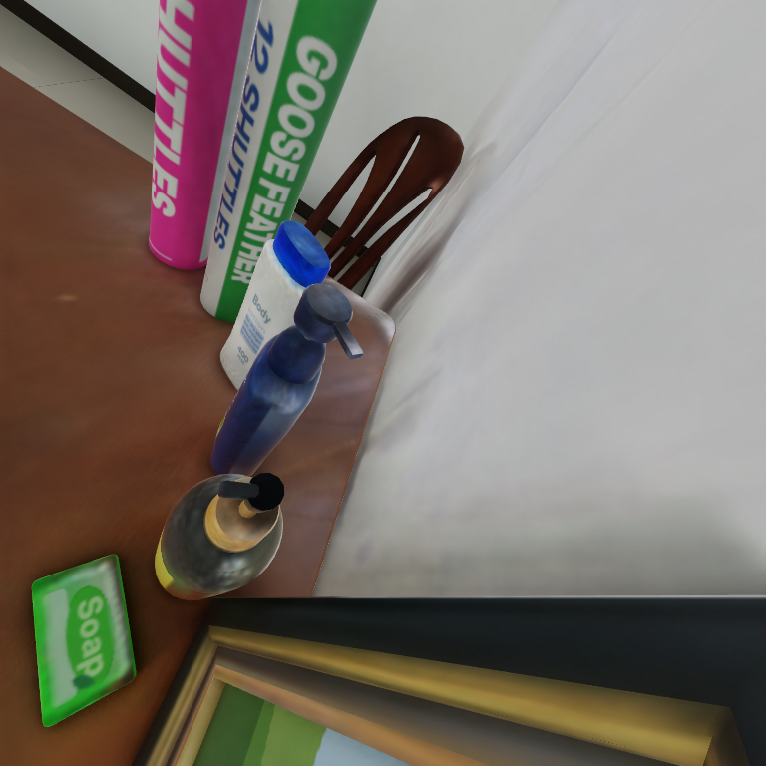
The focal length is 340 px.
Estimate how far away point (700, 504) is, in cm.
11.2
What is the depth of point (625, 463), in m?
0.140
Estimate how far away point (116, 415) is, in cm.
31.5
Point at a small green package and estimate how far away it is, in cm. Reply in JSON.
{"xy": [96, 639], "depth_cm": 22.6}
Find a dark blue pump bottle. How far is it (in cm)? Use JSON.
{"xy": [273, 403], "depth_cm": 22.0}
